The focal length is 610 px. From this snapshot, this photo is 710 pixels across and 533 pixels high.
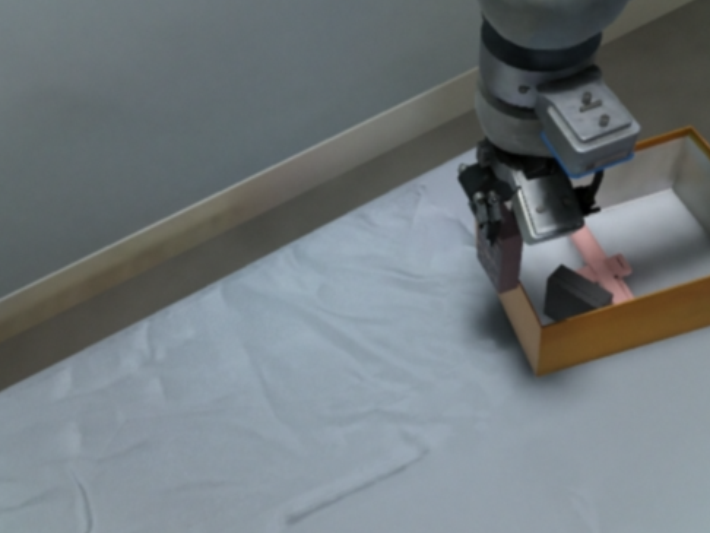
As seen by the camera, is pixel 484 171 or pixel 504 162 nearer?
pixel 504 162

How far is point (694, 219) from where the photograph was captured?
82.6 centimetres

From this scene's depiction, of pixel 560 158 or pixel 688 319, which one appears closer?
pixel 560 158

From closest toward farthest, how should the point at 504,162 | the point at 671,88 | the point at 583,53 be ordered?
the point at 583,53
the point at 504,162
the point at 671,88

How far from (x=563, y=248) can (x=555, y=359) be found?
18.9cm

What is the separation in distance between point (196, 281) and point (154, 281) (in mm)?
122

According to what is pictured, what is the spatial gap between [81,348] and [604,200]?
123.9cm

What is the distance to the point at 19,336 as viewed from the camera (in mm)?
1560

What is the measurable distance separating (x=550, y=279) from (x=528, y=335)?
0.232 ft

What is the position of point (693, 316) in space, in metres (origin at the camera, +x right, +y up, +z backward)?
(0.393, -0.058, -0.707)

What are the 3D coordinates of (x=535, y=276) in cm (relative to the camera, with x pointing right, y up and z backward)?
(24.3, -1.4, -82.1)

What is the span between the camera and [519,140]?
425 millimetres

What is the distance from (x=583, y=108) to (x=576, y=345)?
1.320 feet

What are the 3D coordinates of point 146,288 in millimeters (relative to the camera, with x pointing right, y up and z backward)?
(-536, -56, -1568)

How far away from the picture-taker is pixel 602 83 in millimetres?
371

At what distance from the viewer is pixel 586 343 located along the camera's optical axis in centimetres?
70.1

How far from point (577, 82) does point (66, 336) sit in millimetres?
1466

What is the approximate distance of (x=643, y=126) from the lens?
1.545 meters

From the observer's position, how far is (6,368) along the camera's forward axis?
150.3cm

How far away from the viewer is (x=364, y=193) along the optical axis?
5.285 ft

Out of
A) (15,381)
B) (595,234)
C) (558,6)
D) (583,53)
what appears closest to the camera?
(558,6)

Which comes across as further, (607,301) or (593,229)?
(593,229)

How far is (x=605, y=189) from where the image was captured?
830 mm
